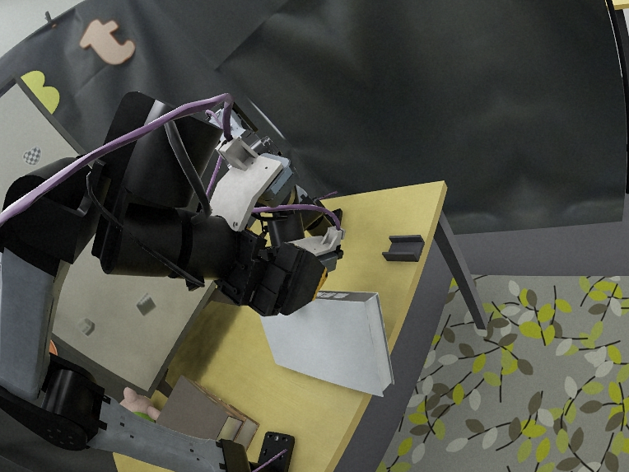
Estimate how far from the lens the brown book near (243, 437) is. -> It's 511 millimetres away.
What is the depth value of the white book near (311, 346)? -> The depth is 502 millimetres.
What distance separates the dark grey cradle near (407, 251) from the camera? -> The dark grey cradle near (407, 251) sits about 614 millimetres away.
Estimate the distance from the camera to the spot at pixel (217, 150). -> I'd say 256 millimetres.
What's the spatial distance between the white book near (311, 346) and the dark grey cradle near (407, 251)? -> Around 279 millimetres, point to point.
